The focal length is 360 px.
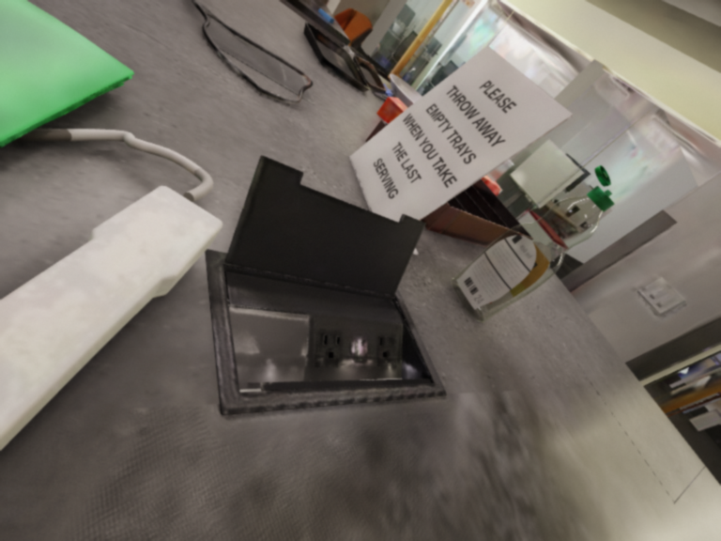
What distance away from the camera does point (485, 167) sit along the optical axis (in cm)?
43.8

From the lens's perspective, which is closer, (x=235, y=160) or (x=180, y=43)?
(x=235, y=160)

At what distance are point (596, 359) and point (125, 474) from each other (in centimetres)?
85.8

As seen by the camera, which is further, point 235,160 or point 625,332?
point 625,332

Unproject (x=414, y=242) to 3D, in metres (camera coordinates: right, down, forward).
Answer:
(0.060, -0.031, 0.405)

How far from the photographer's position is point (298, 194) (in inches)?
11.92

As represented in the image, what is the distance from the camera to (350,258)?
0.362m

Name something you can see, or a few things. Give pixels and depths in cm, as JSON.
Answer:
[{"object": "white power strip", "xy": [82, 295], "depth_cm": 17.6}, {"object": "black outlet box lid", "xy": [336, 234], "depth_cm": 34.0}, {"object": "black tray", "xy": [338, 64], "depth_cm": 102.1}, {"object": "clear bottle", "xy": [503, 275], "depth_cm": 47.7}, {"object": "white power cord", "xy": [172, 155], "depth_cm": 29.5}, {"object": "white printed sign", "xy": [451, 154], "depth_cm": 48.0}]

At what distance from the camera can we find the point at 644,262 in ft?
5.858

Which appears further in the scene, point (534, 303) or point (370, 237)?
point (534, 303)

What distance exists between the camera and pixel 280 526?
19.7cm

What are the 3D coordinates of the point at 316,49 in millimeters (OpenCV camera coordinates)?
(-111, -561, 925)

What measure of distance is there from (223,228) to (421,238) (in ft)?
1.149

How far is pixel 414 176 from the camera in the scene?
50.4cm

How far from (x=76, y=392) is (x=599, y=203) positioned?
1.641ft

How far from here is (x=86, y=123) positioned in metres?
0.295

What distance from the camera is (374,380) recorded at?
1.027ft
